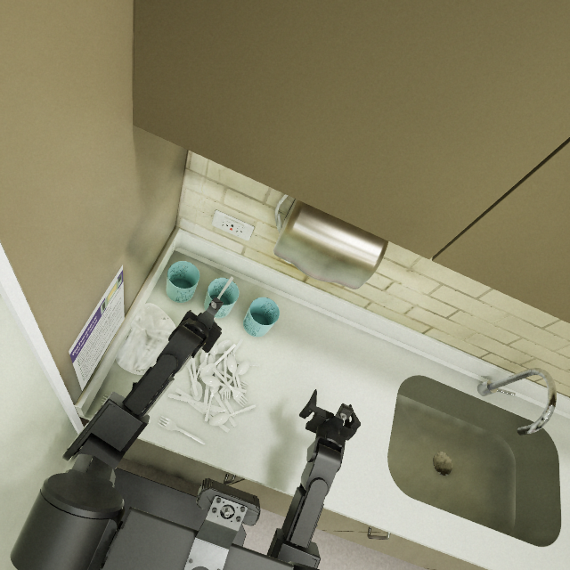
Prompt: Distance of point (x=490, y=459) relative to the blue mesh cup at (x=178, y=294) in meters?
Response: 1.29 m.

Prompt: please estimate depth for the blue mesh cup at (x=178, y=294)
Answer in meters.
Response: 1.31 m.

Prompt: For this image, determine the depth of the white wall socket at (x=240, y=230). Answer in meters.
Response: 1.29 m.

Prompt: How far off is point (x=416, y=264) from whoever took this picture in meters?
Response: 1.20 m.

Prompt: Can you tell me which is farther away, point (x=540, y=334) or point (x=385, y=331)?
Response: Point (x=385, y=331).

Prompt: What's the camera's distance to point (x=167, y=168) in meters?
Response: 0.99 m.

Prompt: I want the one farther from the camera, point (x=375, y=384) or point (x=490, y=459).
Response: Point (x=490, y=459).

